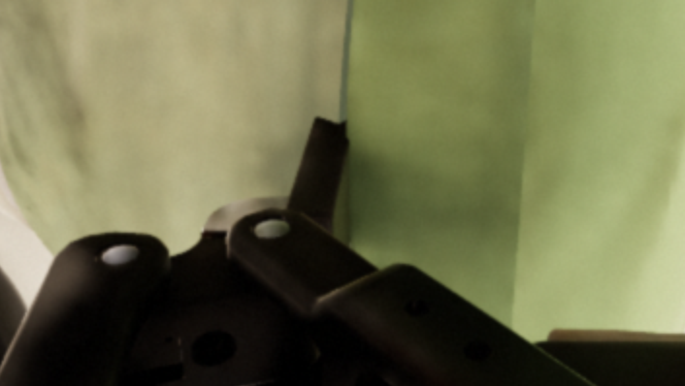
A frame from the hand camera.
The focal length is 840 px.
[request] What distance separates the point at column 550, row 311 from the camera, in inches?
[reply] 6.4
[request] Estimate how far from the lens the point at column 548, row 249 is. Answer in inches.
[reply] 6.0
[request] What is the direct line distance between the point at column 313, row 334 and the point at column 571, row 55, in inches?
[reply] 2.7
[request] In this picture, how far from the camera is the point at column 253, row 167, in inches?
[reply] 6.3
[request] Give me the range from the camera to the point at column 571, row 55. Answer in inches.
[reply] 5.3
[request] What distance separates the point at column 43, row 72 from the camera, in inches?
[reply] 7.6
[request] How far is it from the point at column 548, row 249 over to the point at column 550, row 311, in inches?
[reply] 0.7
